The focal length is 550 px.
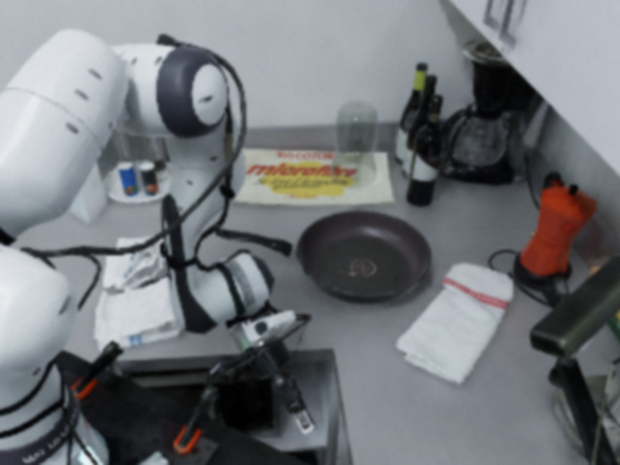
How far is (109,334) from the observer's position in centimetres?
113.0

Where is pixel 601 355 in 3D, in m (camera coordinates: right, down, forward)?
(0.589, 0.252, 1.124)

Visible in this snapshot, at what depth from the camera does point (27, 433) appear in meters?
0.575

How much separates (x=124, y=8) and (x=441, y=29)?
846mm

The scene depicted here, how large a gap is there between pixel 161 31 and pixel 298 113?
1.454 feet

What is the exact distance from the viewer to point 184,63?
0.620 metres

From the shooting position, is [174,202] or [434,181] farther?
[434,181]

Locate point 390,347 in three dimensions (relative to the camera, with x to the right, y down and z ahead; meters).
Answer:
(0.165, 0.241, 1.129)

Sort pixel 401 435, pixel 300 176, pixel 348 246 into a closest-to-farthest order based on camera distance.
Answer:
pixel 401 435
pixel 348 246
pixel 300 176

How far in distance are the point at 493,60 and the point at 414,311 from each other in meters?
0.708

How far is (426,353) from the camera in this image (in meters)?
1.103

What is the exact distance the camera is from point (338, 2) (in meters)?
1.498

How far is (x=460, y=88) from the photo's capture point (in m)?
1.681

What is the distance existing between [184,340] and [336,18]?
94.7 cm

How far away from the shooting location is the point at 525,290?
1.261 m

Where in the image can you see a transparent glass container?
[359,172]

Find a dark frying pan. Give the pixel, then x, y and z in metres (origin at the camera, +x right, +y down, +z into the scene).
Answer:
(390, 250), at (0.197, 0.048, 1.374)

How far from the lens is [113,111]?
58.9cm

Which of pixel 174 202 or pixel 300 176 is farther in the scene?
pixel 300 176

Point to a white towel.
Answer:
[443, 342]
